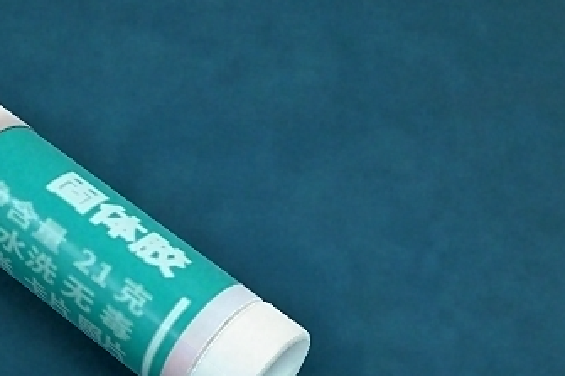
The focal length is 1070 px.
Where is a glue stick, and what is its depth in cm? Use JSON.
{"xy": [123, 285], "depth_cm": 18.6}
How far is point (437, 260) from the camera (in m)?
0.23
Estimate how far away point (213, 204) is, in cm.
22.6
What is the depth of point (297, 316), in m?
0.21
